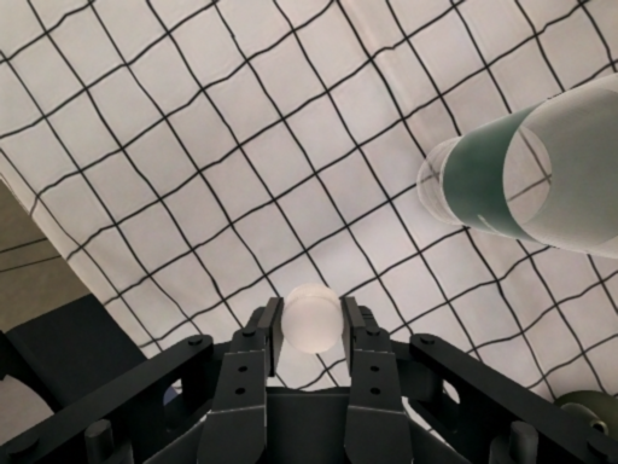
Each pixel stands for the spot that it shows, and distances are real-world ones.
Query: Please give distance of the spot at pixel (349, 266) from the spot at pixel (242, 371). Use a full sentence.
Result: As the crow flies, the spot at pixel (349, 266) to the spot at pixel (242, 371) is 16cm.
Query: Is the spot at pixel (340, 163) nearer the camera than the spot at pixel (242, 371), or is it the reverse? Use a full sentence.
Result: Of the spot at pixel (340, 163) and the spot at pixel (242, 371), nearest the camera position is the spot at pixel (242, 371).
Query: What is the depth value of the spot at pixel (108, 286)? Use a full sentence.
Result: The scene depth at the spot at pixel (108, 286) is 24cm.
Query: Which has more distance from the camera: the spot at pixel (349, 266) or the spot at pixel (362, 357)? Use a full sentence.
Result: Checking the spot at pixel (362, 357) against the spot at pixel (349, 266), the farther from the camera turns out to be the spot at pixel (349, 266).
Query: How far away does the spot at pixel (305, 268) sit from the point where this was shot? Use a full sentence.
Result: From the lens, the spot at pixel (305, 268) is about 23cm away.
